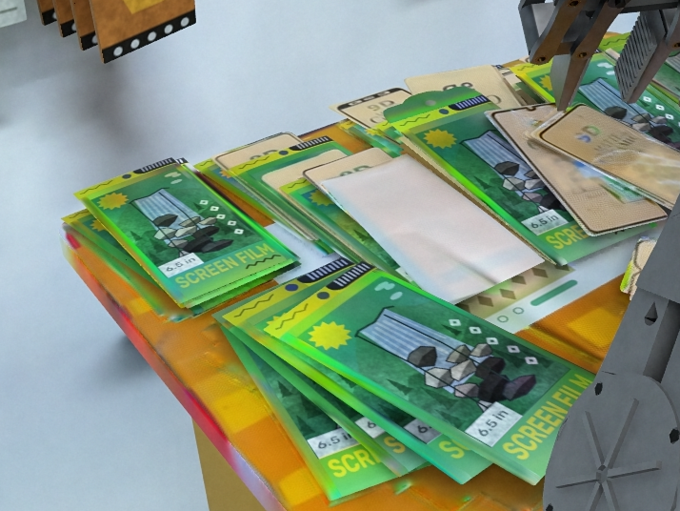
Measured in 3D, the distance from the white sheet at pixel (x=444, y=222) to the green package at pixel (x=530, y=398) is 19.6 cm.
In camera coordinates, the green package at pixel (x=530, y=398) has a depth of 55.9 cm.
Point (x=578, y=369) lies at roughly 58.0 cm from the camera.
